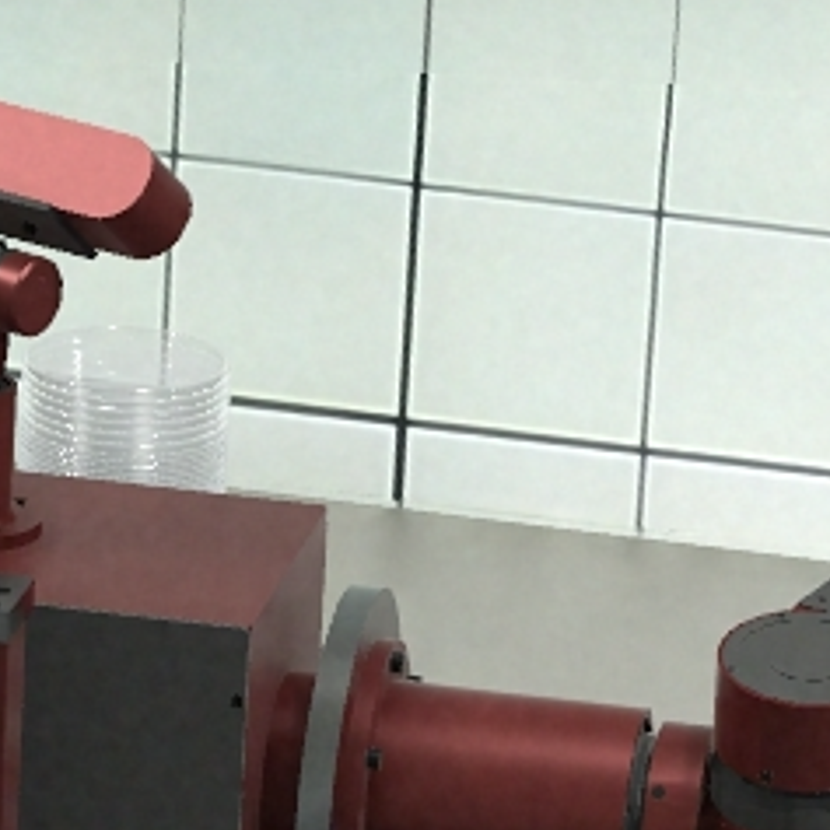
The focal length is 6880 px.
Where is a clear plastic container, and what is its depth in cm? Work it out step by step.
Pixel: (141, 365)
Edge pixels: (24, 362), (231, 362)
Apparent size = 231 − 24 = 207 px
Physical size ≈ 10.7 cm
Depth = focal length × physical size ÷ apparent size = 6880 × 10.7 ÷ 207 = 355.6 cm
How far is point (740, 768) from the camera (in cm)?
309.3
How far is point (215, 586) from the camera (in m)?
3.09
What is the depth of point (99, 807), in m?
3.08
